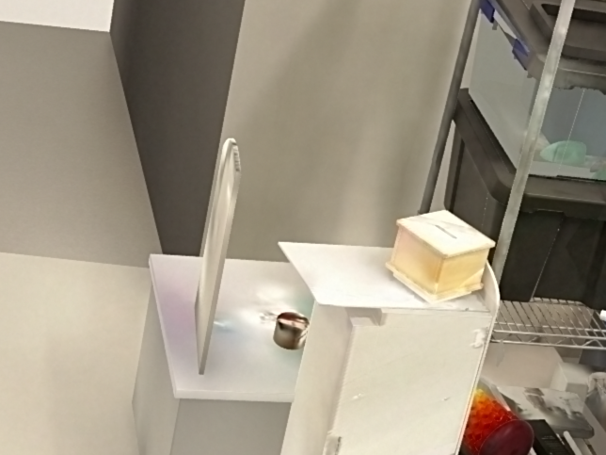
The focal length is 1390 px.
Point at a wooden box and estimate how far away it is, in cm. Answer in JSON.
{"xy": [439, 263], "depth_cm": 279.7}
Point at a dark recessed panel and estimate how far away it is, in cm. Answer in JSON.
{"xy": [596, 31], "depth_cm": 310.9}
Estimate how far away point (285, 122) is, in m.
3.819
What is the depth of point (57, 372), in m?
3.794
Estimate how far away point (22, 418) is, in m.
3.579
